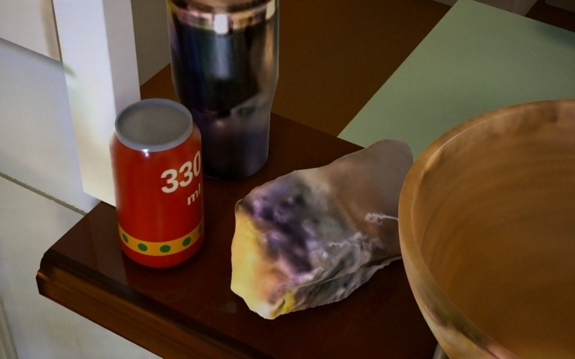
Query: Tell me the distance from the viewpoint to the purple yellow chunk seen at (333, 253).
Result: approximately 676 millimeters
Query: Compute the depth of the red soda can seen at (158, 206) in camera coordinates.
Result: approximately 691 millimeters
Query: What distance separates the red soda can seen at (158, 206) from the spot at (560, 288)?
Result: approximately 302 millimeters
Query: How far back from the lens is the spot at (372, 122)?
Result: approximately 1153 millimeters
